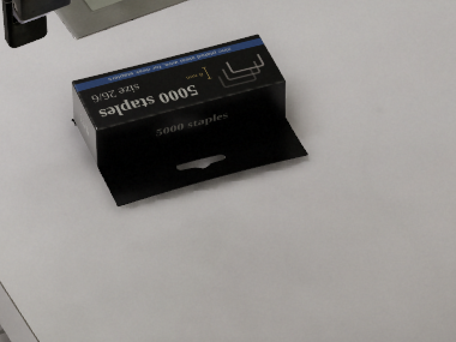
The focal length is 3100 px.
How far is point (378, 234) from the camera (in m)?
1.635
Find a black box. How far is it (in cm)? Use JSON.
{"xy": [118, 121], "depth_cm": 166.5}
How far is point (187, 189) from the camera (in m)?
1.667
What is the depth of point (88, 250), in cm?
163.8
